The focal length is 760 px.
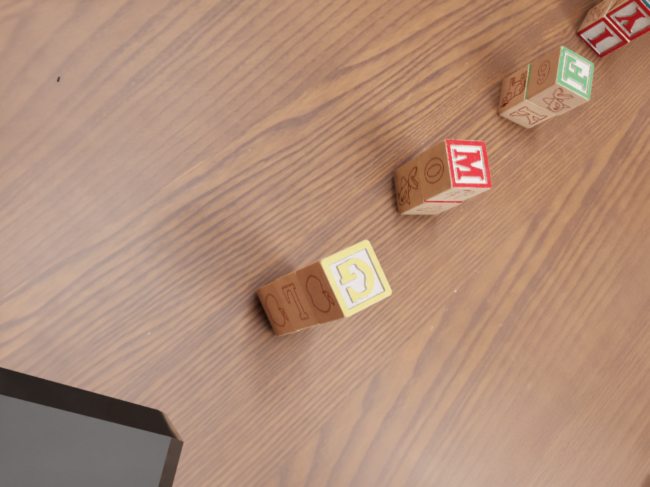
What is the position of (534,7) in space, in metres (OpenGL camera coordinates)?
(0.163, 0.183, -0.588)

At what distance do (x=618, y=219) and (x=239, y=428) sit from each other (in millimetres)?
340

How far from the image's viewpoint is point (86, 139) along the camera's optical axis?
410 millimetres

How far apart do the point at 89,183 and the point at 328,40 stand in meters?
0.186

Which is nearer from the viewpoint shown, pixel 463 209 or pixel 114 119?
pixel 114 119

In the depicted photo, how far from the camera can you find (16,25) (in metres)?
0.406

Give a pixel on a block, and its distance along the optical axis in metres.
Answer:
(565, 76), 0.499 metres

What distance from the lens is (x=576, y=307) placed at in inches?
21.32

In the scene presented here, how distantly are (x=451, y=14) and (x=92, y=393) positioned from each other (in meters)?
0.450

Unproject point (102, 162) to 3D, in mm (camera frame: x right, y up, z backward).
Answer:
(-121, 44, -411)

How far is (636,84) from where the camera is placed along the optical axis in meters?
0.622

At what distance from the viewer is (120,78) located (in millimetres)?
426

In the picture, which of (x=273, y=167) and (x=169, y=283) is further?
(x=273, y=167)

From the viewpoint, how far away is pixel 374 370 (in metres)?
0.458

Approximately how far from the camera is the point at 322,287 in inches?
14.26

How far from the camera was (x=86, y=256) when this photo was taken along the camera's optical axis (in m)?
0.397

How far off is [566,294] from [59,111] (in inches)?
14.12

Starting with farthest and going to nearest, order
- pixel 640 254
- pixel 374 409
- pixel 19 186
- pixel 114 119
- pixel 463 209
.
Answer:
1. pixel 640 254
2. pixel 463 209
3. pixel 374 409
4. pixel 114 119
5. pixel 19 186
